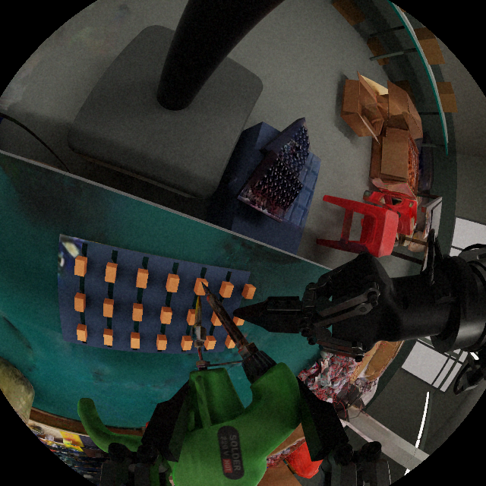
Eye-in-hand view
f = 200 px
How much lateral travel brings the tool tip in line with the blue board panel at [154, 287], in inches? 2.8 inches left
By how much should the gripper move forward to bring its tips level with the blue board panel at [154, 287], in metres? 0.038 metres
